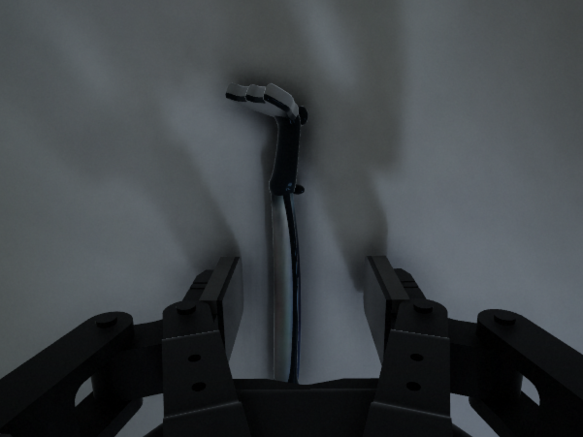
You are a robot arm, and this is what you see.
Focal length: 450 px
> The razor handle near (292, 295) — depth?
Options: 15.5 cm | 33.6 cm | 7.1 cm | 73.0 cm
15.5 cm
> Pixel (391, 33) is how far from the camera?
Options: 23.0 cm | 38.2 cm | 13.9 cm
13.9 cm
> From where this photo was taken, how far away is pixel (447, 125)?
Options: 14.7 cm | 10.0 cm
14.7 cm
> Is pixel (523, 313) nearer the camera than pixel (219, 393), or is it the reverse?
Options: pixel (219, 393) | pixel (523, 313)
pixel (219, 393)
